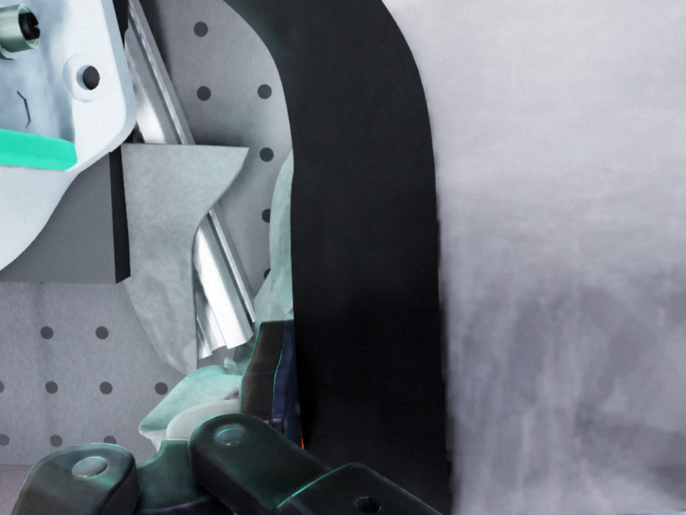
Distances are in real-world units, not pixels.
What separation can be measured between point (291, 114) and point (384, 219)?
4.0cm

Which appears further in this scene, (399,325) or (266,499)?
(399,325)

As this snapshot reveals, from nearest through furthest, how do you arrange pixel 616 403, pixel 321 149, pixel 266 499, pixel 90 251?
pixel 266 499, pixel 616 403, pixel 321 149, pixel 90 251

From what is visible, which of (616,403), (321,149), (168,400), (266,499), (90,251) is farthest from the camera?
(90,251)

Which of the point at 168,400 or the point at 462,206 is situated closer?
the point at 462,206

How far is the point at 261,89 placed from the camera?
322 mm

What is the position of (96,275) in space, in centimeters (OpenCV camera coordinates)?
(-9.3, 0.7, 29.6)

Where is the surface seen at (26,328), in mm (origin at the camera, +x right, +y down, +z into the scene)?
(-141, 32, 350)

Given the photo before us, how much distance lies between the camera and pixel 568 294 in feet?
0.392

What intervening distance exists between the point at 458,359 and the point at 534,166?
33 mm

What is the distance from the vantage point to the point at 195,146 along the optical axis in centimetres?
29.1

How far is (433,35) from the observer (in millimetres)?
138

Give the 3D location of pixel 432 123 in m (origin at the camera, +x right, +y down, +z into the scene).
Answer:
(0.015, -0.023, 0.135)

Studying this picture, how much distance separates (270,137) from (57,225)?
91 mm

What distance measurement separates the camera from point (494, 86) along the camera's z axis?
0.129 m

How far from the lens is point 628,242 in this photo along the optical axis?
0.115 metres

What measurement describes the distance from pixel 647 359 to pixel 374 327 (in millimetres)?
44

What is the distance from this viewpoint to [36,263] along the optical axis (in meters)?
0.297

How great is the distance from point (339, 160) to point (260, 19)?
52mm

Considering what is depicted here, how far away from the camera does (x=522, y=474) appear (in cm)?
12.8

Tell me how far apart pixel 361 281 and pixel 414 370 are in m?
0.017

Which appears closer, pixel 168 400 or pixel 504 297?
pixel 504 297

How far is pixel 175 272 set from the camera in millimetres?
303
